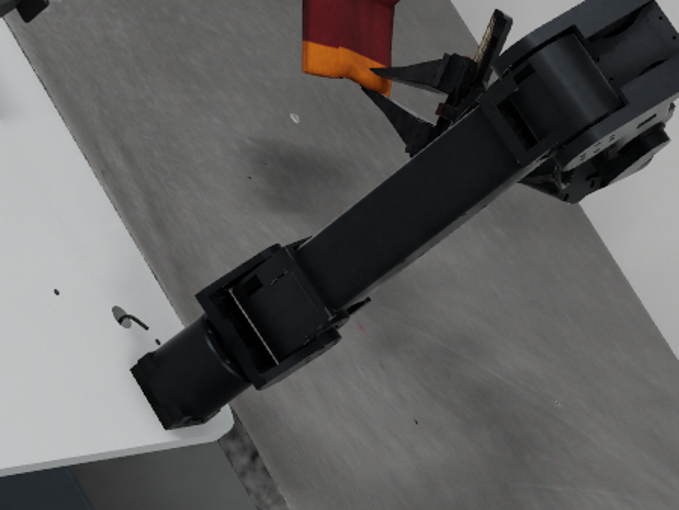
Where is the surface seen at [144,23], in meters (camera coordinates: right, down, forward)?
(-0.158, -0.188, 2.674)

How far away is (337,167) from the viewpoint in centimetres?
278.8

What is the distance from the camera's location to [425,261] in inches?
110.61

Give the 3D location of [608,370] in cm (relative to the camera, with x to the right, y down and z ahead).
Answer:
(24.0, 10.3, 295.8)

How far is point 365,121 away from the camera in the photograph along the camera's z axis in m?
2.881

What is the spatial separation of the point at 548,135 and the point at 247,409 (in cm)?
38.6

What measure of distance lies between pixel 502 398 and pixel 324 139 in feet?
0.871

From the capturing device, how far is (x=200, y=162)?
2.607 metres

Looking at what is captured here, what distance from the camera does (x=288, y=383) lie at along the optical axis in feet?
8.221

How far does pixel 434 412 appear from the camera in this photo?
2660 mm

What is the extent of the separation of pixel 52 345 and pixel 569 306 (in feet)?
2.661

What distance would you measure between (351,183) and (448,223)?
1.851 ft

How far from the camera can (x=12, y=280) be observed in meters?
2.283

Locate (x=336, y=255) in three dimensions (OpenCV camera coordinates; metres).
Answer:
(-0.002, 0.000, 2.272)

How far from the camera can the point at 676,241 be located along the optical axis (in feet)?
10.185

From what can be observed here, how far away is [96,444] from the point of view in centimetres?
224.0
